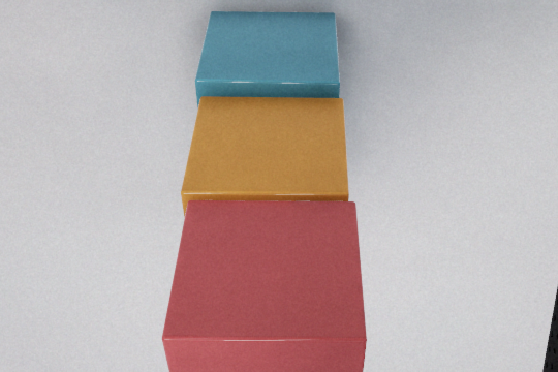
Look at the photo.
Q1. Could you tell me how far to the left or right pixel (145, 224) is from the fingers (cm)?
A1. 5.5cm to the left.

Q2. What left-right and up-down translation of the end effector aligns it with pixel (127, 353), leaving depth alone (cm)?
A2. 7.7cm to the left, 17.2cm down.

Q3. Looking at this frame, how far are the fingertips from the blue block @ (231, 42) (cm)?
A3. 14.1cm.

Q4. Tell me the sideways offset of pixel (277, 109) relative to the end effector. Give it in cm.
A4. 0.3cm to the right.

Q5. what's the forward distance to the orange block @ (271, 144) from the fingertips along the gripper's axis
Give it in cm.
A5. 10.2cm.

Q6. Looking at this photo, what's the depth of pixel (145, 224) (cm)?
A6. 28.7cm.

